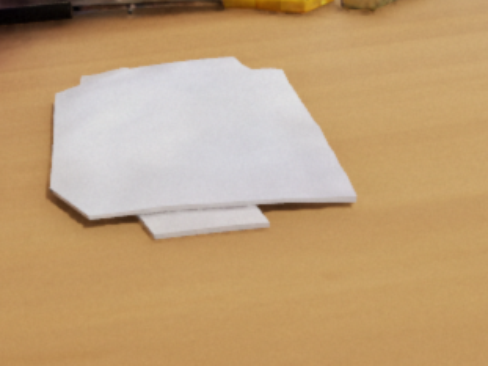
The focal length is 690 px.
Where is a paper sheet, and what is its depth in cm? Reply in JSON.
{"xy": [179, 226], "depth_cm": 16.3}
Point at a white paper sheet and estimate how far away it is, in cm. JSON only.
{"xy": [234, 126], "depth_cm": 21.2}
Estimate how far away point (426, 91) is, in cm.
23.4
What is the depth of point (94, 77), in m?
0.280
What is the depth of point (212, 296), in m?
0.140
